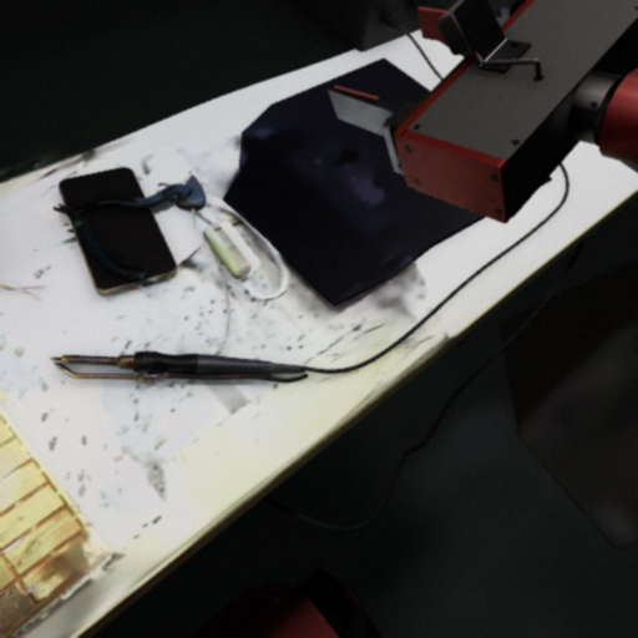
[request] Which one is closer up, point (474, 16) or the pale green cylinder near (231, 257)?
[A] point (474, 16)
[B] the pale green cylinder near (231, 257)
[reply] [A] point (474, 16)
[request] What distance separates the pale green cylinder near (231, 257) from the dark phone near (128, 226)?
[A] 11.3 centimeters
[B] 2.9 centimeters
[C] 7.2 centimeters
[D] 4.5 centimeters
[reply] [A] 11.3 centimeters
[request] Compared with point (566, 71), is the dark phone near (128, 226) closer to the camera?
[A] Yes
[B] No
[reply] [B] No
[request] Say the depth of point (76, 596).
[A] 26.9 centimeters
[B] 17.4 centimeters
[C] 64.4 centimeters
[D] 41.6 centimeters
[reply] [D] 41.6 centimeters
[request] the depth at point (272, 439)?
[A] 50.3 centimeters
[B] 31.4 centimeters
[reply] [A] 50.3 centimeters
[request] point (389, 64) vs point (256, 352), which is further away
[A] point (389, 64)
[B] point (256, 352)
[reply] [A] point (389, 64)
